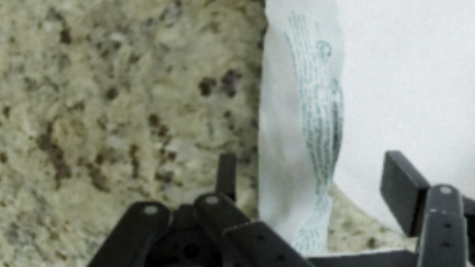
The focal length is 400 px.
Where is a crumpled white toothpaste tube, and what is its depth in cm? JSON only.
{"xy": [312, 28], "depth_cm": 15.7}
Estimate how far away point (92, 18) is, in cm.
17.7
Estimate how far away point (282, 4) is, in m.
0.145
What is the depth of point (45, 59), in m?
0.182
